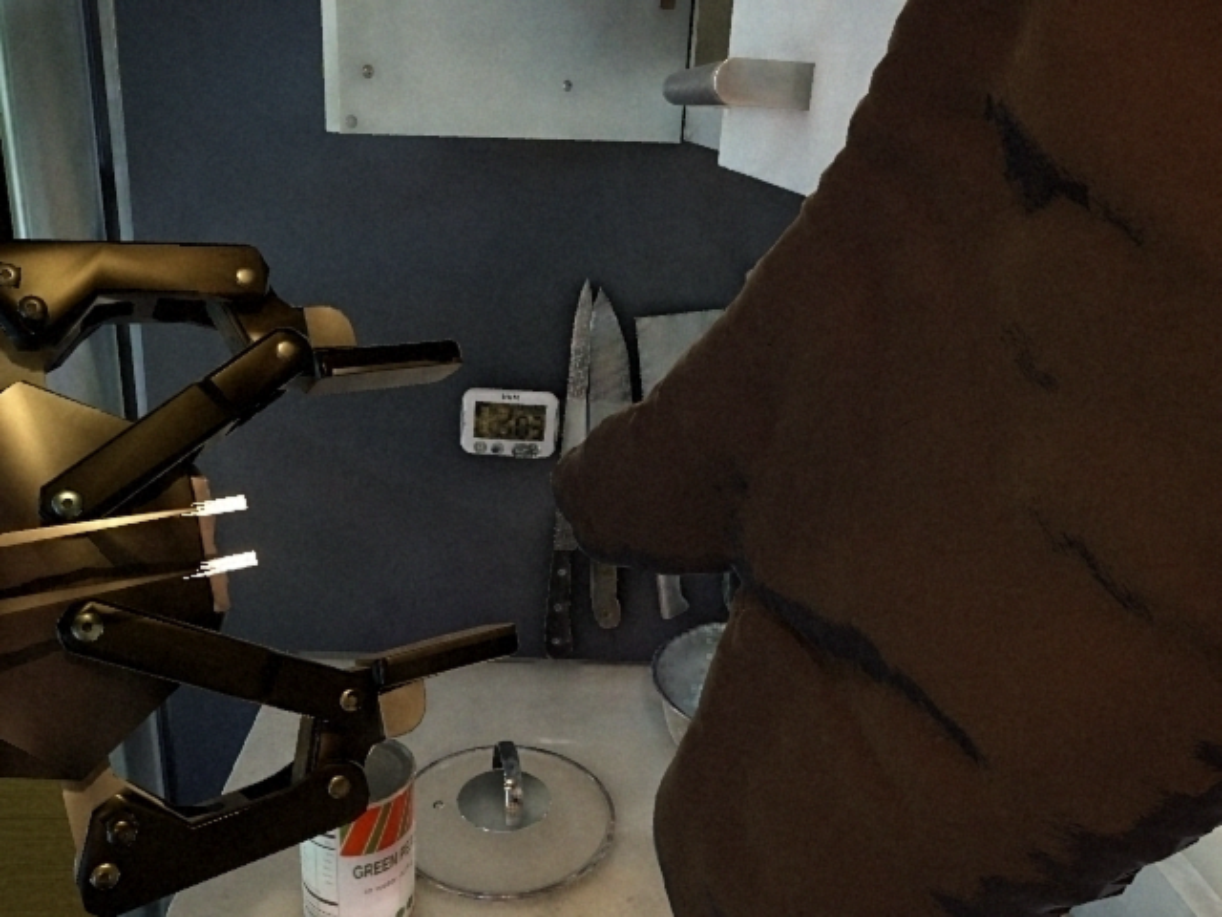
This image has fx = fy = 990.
### Before the grasp: does the kitchen timer fit within a 100 mm grip aperture? Format: JSON
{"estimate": true}

### What's the real length of the kitchen timer, longest dimension in mm? Format: JSON
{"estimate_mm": 85}

### What's the camera depth reading for the slicing knife at (560,621) in mm? Format: JSON
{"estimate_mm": 953}

